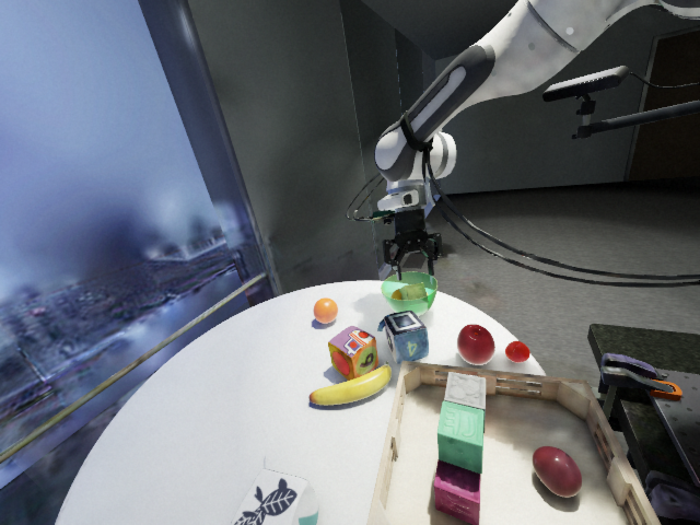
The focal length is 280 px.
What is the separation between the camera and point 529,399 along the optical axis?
1.616 feet

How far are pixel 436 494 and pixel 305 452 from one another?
0.724 feet

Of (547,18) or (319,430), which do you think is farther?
(319,430)

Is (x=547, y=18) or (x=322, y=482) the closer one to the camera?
(x=547, y=18)

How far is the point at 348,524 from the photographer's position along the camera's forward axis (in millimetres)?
378

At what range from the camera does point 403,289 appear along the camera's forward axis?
2.457ft

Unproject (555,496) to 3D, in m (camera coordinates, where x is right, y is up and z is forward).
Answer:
(0.266, -0.303, 0.366)

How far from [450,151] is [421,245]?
215 mm

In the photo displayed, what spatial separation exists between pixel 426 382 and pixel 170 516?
0.46 metres

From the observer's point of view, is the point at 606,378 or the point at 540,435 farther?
the point at 606,378

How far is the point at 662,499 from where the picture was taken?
34.1cm

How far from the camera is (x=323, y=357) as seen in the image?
683mm

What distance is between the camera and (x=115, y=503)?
1.484ft

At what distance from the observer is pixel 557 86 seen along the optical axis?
721 millimetres

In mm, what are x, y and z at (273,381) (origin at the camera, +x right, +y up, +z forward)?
(-172, -268, 638)

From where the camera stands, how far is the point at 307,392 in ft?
1.95

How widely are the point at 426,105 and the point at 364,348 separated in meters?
0.46
